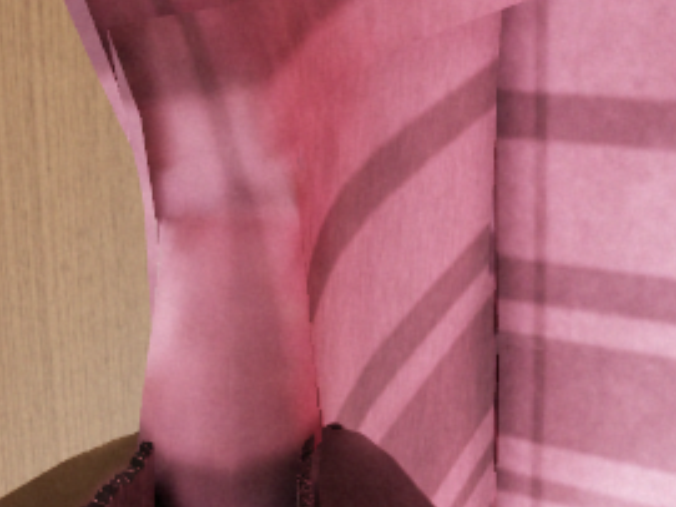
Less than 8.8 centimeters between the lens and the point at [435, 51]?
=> no
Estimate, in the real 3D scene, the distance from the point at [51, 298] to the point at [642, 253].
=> 13.3 centimeters
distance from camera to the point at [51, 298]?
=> 25.1 centimeters
